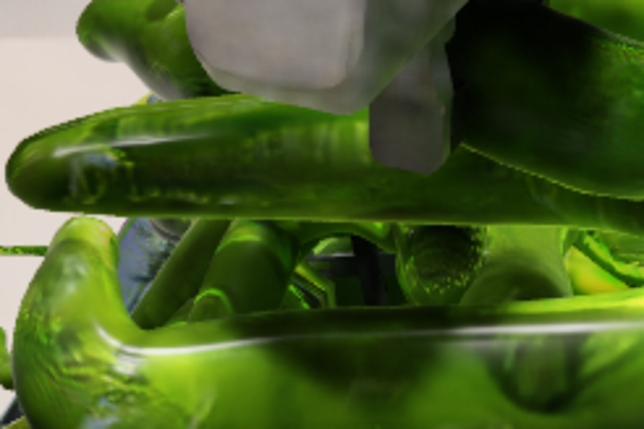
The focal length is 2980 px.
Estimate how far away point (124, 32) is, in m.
0.814
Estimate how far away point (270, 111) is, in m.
0.747
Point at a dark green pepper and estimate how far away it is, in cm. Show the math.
Pixel: (624, 103)
Endpoints: (588, 193), (634, 39)
Span in pixels = √((634 - 588)² + (193 - 39)²) = 161 px
Actual span ≈ 3.6 cm
Distance from the camera = focal length · actual span / span in pixels = 2980 · 3.6 / 161 = 66.6 cm
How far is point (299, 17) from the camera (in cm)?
57.5
